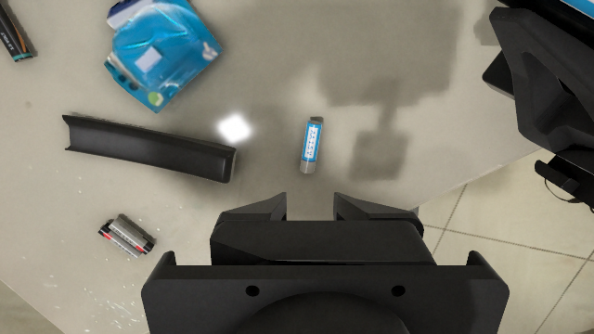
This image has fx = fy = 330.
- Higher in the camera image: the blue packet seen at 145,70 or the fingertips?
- In the camera image, the blue packet seen at 145,70 appears higher than the fingertips.
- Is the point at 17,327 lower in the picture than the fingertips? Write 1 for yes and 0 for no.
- 1.
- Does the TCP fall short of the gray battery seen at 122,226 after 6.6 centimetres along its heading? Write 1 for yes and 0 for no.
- 1
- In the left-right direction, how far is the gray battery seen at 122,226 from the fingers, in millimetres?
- Close to 191 millimetres to the left.
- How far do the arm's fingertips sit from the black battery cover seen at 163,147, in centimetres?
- It's 17.7 centimetres.
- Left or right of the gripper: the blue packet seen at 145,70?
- That's left.
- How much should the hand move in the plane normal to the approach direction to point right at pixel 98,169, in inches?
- It's 8.2 inches to the left and 1.4 inches down.
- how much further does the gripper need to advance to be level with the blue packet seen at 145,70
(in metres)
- About 0.113 metres.
